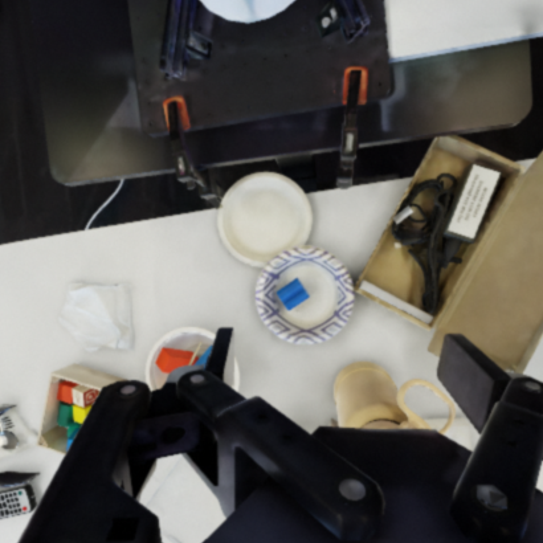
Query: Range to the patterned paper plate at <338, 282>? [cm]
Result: around 60.0 centimeters
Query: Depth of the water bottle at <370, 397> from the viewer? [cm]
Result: around 44.3 centimeters
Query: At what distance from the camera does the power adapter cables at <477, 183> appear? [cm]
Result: around 55.4 centimeters
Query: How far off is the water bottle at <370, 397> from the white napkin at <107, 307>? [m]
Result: around 0.460 meters
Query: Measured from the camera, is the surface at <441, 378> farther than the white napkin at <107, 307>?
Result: no
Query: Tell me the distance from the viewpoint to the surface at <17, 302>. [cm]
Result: around 69.3 centimeters
